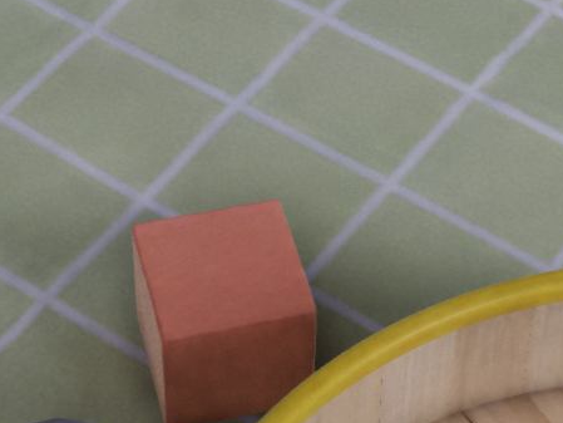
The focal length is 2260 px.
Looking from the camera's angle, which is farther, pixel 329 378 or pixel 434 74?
pixel 434 74

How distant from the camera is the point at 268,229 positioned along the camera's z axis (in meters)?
0.51

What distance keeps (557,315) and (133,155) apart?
143 millimetres

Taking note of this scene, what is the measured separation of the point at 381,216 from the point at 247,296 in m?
0.07

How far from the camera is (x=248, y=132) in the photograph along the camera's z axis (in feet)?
1.90

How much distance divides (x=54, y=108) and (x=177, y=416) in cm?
10.7

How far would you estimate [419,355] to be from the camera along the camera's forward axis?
46.6 centimetres

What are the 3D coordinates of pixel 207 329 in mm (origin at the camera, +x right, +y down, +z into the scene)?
(-16, 26, 495)

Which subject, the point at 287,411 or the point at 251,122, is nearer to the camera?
the point at 287,411

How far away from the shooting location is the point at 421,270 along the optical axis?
0.55 m

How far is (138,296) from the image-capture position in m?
0.53

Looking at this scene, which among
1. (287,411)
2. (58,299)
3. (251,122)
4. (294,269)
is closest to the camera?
(287,411)

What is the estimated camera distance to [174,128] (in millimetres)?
579

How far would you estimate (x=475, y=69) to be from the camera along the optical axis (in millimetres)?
593

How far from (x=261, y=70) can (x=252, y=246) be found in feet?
0.31

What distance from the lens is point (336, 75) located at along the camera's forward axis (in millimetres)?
592

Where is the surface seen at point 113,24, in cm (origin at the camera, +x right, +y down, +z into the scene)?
(-4.5, -5.0, 60.4)
